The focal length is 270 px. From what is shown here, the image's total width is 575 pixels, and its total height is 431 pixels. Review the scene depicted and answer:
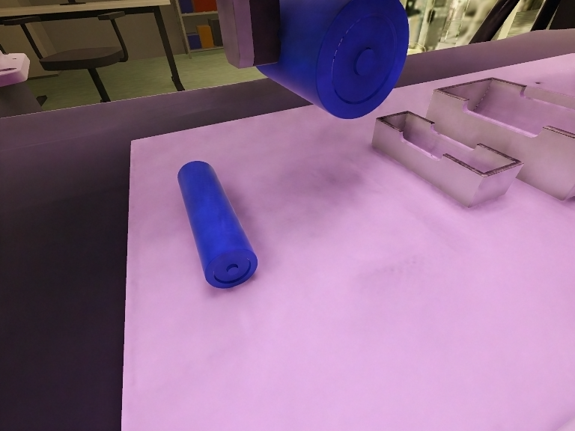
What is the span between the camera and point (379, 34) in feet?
0.24

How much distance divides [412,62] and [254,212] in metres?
0.28

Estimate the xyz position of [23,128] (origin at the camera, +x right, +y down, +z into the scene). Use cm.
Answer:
(-18.2, -6.0, 18.3)

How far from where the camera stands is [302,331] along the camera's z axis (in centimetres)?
6.2

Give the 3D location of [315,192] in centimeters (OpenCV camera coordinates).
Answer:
(1.1, -0.9, 10.2)

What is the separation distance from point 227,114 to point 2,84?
0.26 meters

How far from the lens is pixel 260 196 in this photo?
4.02 inches

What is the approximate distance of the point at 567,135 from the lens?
0.09 m

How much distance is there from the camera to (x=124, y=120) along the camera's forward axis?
0.609ft

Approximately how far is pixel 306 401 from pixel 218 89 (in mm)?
249

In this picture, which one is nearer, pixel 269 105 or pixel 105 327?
pixel 105 327

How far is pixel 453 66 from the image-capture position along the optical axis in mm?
255

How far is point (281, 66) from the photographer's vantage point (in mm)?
89

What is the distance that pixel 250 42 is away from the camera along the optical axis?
0.266 feet

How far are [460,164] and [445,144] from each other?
0.03 m

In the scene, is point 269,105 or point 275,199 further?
point 269,105

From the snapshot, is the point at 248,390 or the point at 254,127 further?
the point at 254,127

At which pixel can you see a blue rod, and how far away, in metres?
(226, 249), 0.063 metres
